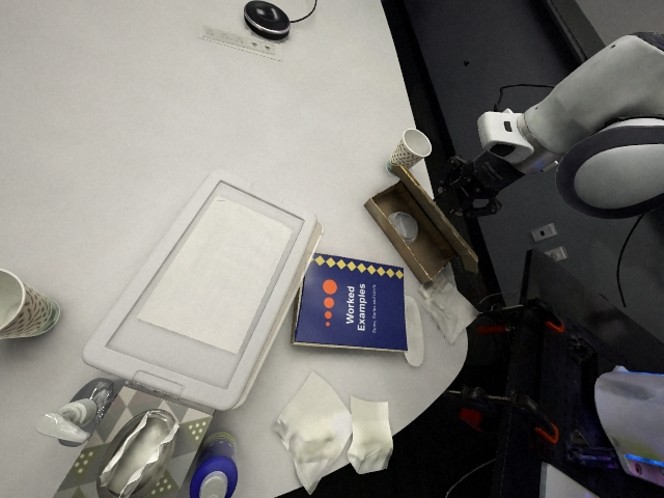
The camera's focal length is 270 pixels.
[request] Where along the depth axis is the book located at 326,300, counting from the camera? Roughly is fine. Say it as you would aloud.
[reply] fifty-three centimetres
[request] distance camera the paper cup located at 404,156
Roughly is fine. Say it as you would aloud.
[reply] seventy centimetres
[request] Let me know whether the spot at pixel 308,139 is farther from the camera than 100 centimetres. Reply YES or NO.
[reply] NO
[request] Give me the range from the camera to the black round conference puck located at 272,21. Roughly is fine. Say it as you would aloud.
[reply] seventy-nine centimetres
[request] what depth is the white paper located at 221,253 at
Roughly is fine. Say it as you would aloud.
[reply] forty-one centimetres
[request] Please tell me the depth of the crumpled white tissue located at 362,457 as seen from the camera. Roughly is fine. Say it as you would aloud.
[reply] forty-eight centimetres
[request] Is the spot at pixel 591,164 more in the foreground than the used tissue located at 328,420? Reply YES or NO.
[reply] YES
